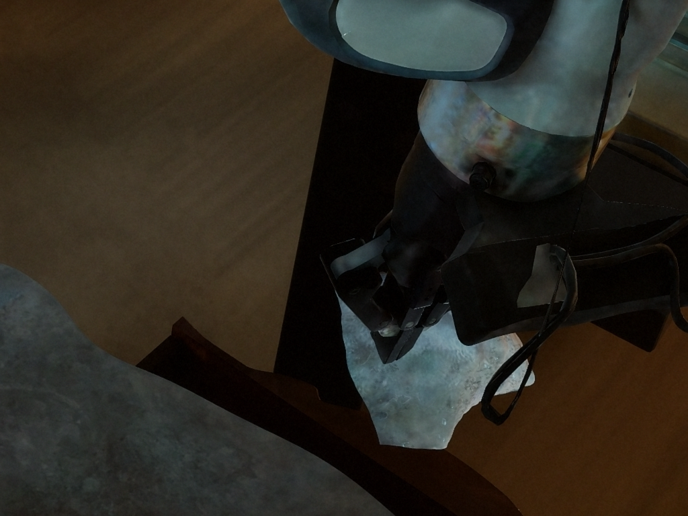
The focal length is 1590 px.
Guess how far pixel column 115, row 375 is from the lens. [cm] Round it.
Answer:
90 cm
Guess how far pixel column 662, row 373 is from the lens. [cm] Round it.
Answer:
171 cm
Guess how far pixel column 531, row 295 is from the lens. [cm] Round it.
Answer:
70 cm
